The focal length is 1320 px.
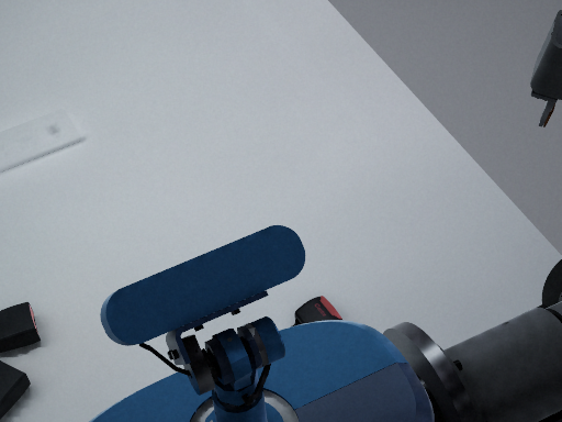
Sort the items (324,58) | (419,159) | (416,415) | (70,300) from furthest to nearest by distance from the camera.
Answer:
(324,58) > (419,159) > (70,300) > (416,415)

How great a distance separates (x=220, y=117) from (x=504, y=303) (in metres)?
0.525

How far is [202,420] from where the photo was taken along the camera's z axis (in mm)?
1079

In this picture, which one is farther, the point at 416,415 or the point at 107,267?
the point at 107,267

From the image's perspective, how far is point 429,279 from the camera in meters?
1.738

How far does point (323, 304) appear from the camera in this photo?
1.684 meters

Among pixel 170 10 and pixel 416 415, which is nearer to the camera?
pixel 416 415

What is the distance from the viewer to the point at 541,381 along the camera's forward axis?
3.809ft

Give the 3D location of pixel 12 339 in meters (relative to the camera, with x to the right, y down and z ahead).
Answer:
(-0.341, 0.162, 1.681)

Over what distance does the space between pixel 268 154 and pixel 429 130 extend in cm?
23.7

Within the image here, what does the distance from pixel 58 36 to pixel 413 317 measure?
2.554 ft

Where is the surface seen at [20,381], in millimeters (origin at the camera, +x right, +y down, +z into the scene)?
(-322, 211, 1634)

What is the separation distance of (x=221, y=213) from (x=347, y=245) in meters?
0.185

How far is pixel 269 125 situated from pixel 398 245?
0.295 m

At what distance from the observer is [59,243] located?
181.7cm

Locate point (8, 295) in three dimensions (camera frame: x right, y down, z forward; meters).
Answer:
(-0.363, 0.112, 1.762)

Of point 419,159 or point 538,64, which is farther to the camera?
point 419,159

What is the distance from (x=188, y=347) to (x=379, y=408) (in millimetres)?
192

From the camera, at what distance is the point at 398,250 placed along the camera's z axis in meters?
1.774

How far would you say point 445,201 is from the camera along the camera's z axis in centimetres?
182.7

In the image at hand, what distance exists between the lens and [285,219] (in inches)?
71.74

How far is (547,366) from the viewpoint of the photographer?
3.817 feet

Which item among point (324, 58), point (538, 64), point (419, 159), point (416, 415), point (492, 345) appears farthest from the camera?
point (324, 58)
